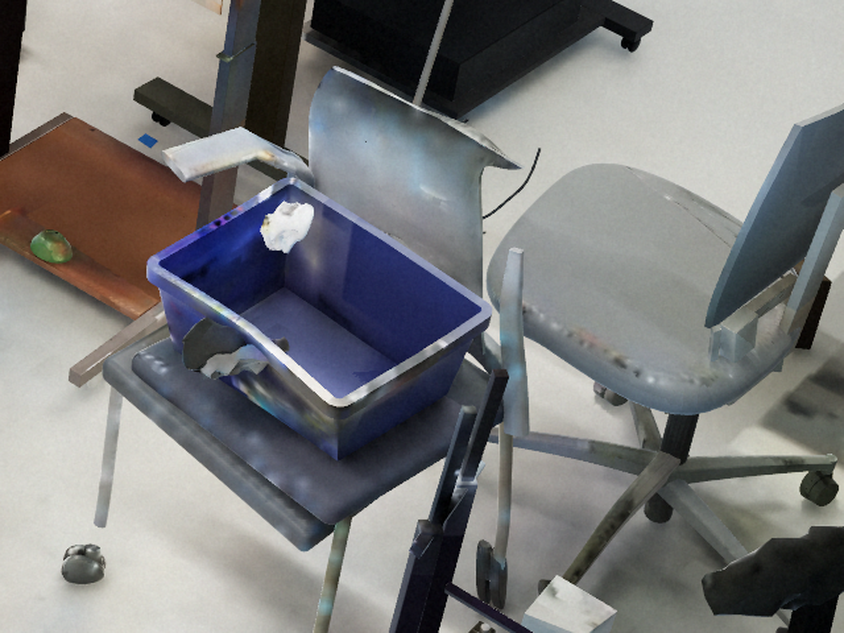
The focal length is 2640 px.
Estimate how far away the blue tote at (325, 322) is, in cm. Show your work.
Real size ~ 46.0 cm
Endpoints: (192, 232), (438, 399)
Apparent size = sqrt((438 - 192)**2 + (399 - 232)**2) = 297 px
Depth = focal length * real size / apparent size = 2640 * 46.0 / 297 = 408.9 cm
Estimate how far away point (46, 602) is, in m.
4.37
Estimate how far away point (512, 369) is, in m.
4.13
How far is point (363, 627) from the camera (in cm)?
443.8
